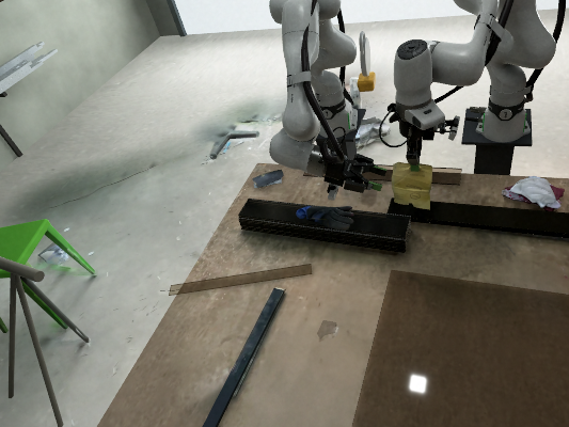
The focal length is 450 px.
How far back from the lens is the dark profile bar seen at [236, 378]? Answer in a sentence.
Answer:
From where the picture was taken, the dark profile bar seen at [236, 378] is about 1.18 m away.
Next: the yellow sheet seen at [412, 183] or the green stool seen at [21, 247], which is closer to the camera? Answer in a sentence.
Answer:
Between the yellow sheet seen at [412, 183] and the green stool seen at [21, 247], the one that comes first in depth is the yellow sheet.
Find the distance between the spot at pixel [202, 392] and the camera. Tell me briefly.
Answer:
The spot at pixel [202, 392] sits 1.19 m from the camera.
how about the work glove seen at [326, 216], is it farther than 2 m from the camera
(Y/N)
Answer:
N
